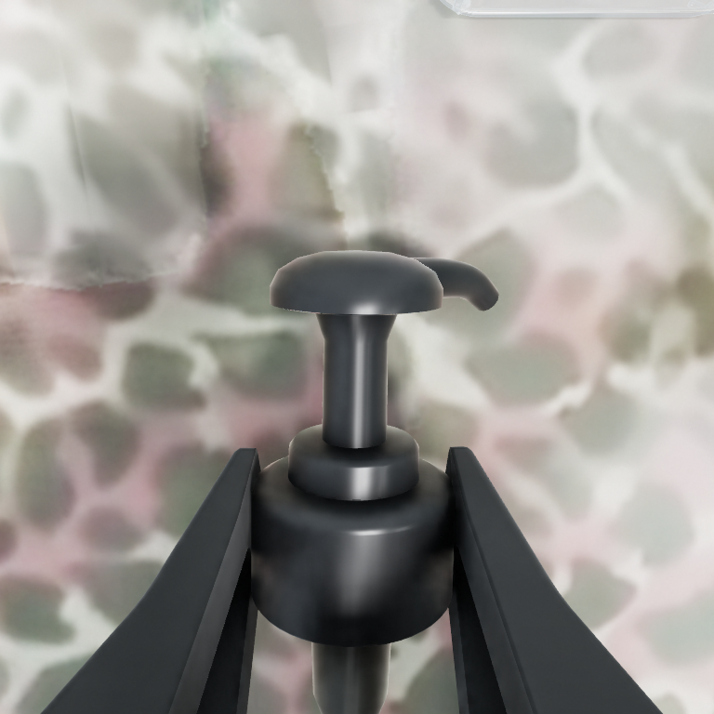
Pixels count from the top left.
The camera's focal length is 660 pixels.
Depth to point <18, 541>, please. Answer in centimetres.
14.3

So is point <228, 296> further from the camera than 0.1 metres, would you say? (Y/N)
Y

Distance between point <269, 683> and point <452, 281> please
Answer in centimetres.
10.1

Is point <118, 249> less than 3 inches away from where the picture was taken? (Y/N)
N

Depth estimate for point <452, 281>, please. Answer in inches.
4.0

